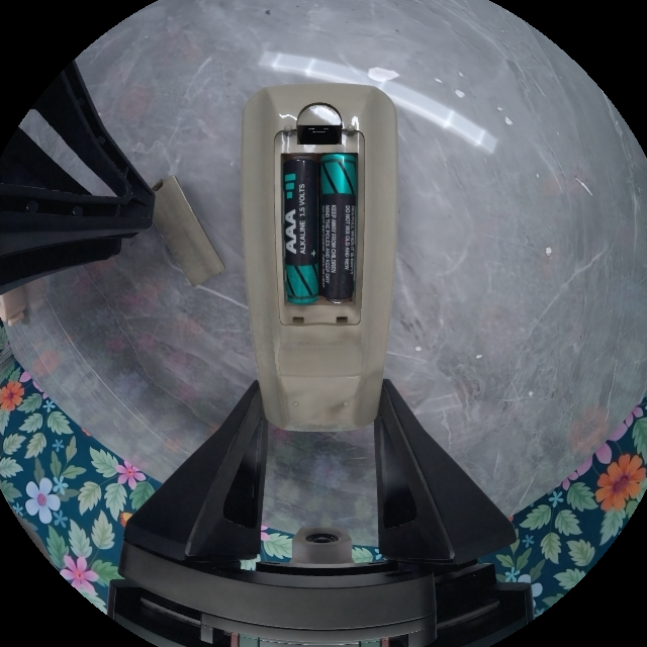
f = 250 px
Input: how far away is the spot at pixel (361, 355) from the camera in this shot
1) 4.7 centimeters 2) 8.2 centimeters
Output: 2
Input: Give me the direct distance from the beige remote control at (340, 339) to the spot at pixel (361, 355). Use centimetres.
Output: 1.1 centimeters
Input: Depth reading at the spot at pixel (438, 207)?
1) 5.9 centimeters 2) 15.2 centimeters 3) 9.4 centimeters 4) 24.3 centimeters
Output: 3
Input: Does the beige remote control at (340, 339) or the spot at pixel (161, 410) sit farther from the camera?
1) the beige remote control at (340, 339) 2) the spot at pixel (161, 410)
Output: 2
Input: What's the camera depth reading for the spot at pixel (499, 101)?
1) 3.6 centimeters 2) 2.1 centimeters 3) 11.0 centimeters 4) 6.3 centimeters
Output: 4
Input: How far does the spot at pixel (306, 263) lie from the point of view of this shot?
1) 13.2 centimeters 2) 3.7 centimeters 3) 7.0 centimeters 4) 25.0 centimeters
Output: 3
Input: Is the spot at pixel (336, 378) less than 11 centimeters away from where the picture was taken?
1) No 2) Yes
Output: 2
